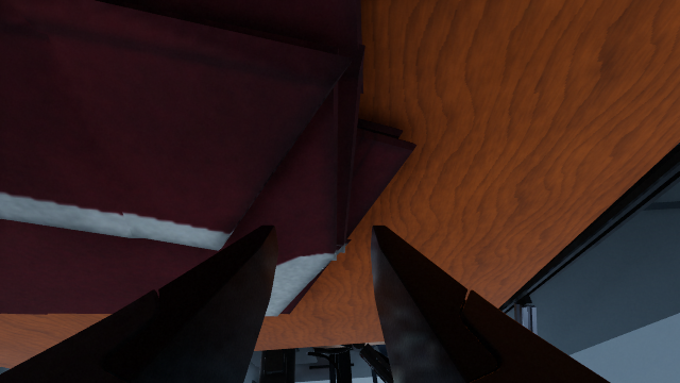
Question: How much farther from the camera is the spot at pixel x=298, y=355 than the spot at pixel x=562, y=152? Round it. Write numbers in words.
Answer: Forty-eight centimetres.

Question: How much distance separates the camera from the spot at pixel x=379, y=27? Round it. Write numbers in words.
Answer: Eight centimetres.

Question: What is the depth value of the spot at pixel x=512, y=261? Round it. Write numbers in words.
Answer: Nineteen centimetres.

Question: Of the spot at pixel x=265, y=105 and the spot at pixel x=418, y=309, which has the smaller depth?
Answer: The spot at pixel x=418, y=309.

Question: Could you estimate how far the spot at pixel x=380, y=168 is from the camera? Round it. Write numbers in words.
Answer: Ten centimetres.

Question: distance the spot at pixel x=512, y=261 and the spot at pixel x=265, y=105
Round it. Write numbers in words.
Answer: Eighteen centimetres.

